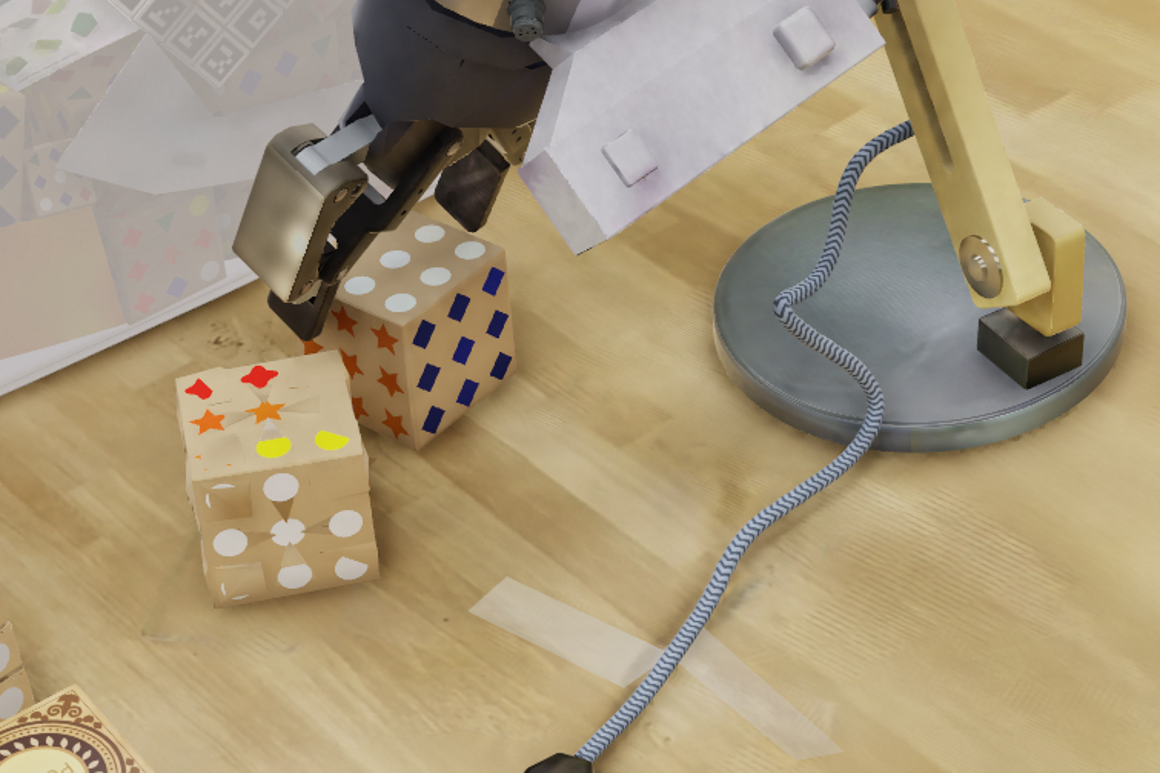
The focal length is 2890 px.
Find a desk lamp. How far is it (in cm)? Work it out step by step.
Location: (918, 280)
Endpoints: (720, 273), (1118, 357)
Span in the image = √((1118 - 720)² + (357 - 273)²) = 407 px
Real span ≈ 14.6 cm
Depth = focal length × real span / span in the image = 2890 × 14.6 / 407 = 103.7 cm
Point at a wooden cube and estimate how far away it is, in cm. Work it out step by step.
Location: (288, 464)
Endpoints: (261, 362), (303, 593)
Span in the image = √((303 - 261)² + (593 - 362)²) = 235 px
Real span ≈ 7.7 cm
Depth = focal length × real span / span in the image = 2890 × 7.7 / 235 = 94.7 cm
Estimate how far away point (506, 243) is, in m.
1.107
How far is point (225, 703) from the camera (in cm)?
91.4
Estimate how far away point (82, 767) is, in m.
0.814
